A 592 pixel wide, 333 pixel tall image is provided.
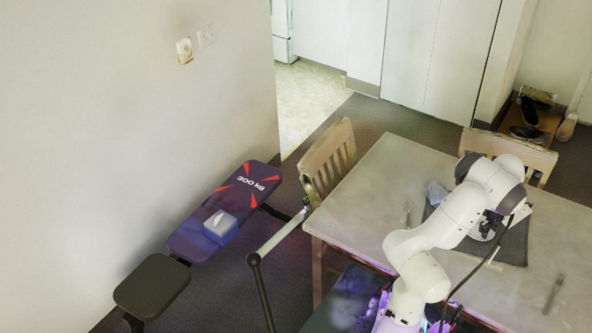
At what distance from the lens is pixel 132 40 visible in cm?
214.2

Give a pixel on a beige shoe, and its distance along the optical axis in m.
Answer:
[565, 135], 3.674 m

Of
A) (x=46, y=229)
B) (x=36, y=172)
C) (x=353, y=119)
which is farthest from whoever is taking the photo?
(x=353, y=119)

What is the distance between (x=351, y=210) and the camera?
2250 mm

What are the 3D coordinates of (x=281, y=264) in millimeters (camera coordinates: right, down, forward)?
(-82, 564, 2986)

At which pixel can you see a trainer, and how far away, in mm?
(526, 134), 3679 mm

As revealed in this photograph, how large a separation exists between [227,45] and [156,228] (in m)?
1.032

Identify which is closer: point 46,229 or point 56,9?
point 56,9

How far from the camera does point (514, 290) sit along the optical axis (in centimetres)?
192.2

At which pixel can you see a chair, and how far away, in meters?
(311, 162), 2.320 meters

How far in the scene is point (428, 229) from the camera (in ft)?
4.869

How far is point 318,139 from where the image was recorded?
7.873ft

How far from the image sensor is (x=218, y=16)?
2.529 metres

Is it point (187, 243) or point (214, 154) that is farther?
point (214, 154)

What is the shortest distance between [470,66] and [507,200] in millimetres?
2302

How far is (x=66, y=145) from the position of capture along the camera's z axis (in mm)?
2060

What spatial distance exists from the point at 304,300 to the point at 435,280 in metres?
1.447

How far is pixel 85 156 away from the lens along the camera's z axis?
2159 millimetres

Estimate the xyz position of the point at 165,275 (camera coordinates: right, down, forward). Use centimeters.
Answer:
(-61.8, 51.6, 244.0)

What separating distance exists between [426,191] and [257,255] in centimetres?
90.0
